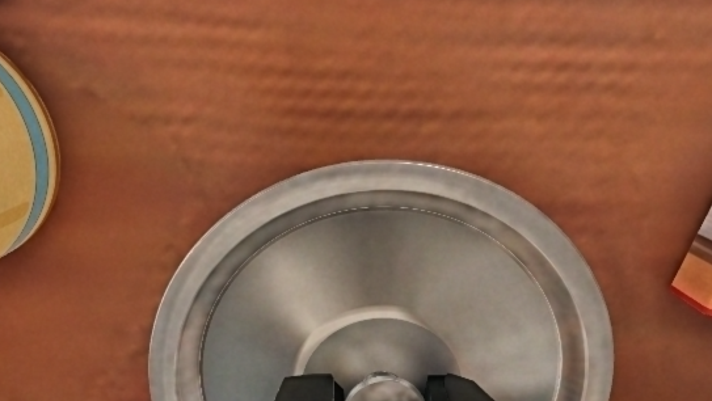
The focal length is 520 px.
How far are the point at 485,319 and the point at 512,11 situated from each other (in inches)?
3.04

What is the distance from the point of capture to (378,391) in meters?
0.103

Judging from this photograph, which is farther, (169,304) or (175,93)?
(175,93)

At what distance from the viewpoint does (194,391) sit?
0.376ft

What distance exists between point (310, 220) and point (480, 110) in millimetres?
61

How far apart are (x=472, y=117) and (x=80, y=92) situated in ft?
0.339

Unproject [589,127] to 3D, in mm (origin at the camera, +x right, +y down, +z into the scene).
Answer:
(62, -19, 142)

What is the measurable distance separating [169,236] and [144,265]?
1.2 cm

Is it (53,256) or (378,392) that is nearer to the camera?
(378,392)

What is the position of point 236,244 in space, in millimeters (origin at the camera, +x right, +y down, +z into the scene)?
(-24, 9, 103)

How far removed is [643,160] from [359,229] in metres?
0.088

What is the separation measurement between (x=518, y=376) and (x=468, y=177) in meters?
0.048

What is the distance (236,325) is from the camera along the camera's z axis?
4.35 inches

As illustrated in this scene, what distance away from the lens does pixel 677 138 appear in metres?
0.143

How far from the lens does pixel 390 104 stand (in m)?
0.138

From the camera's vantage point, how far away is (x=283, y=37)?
0.133 metres

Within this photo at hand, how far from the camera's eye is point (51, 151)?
0.438 ft

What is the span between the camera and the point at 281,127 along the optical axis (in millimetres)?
139

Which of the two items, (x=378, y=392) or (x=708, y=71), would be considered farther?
(x=708, y=71)

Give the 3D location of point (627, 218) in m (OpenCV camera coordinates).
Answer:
(0.076, 0.005, 0.149)

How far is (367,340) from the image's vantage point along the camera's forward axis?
0.109 meters
